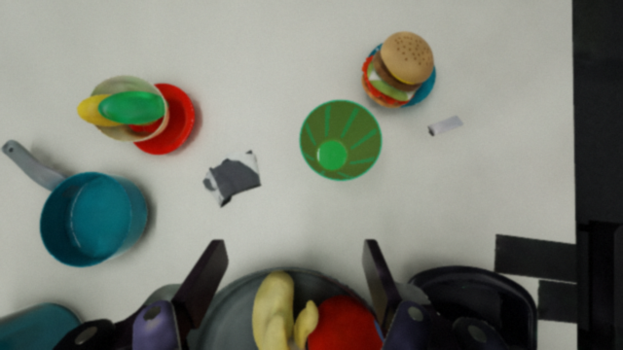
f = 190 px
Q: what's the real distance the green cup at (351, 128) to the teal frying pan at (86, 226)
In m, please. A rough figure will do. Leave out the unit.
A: 0.37
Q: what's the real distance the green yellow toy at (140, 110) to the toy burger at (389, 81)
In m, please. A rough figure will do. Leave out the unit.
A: 0.29
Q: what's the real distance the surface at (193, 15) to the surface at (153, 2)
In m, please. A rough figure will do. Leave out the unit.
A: 0.06
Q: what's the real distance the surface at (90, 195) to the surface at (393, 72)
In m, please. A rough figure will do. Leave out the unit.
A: 0.42
